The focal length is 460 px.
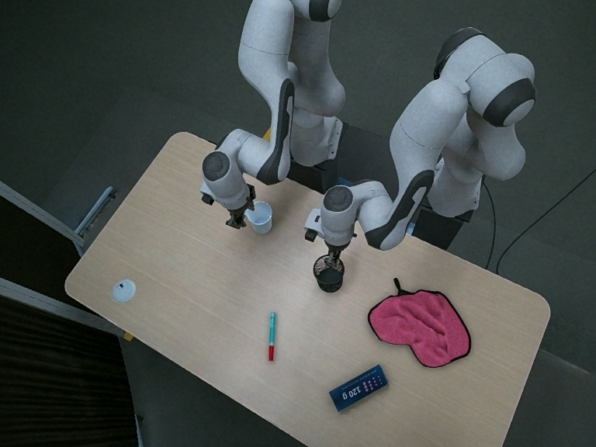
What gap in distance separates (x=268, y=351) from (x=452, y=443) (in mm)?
568

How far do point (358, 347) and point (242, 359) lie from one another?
1.142 ft

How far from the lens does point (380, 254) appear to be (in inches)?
58.13

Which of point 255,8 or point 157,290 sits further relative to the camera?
point 157,290

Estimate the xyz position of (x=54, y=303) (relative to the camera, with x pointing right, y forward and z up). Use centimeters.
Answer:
(-82.0, 156.2, -26.8)

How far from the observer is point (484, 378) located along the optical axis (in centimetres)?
131.2

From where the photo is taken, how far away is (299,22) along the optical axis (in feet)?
3.704

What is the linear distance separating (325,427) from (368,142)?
1331 millimetres

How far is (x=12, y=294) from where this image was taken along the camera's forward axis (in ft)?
4.435

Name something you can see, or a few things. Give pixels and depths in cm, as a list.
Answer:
- dark blue box [357, 393]: 129.5 cm
- pink towel [407, 315]: 137.7 cm
- black mesh pen holder [324, 279]: 145.9 cm

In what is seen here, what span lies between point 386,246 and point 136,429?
1.312m

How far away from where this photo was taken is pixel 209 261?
4.987 feet

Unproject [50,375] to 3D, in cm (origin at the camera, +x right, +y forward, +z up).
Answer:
(-72.7, 136.0, -44.5)

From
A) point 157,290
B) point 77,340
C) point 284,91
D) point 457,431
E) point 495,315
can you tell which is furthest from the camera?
point 77,340

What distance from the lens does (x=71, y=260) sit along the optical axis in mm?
1982

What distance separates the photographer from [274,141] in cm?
108.5

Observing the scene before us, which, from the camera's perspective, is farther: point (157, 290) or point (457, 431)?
point (157, 290)

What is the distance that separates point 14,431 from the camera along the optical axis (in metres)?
1.136
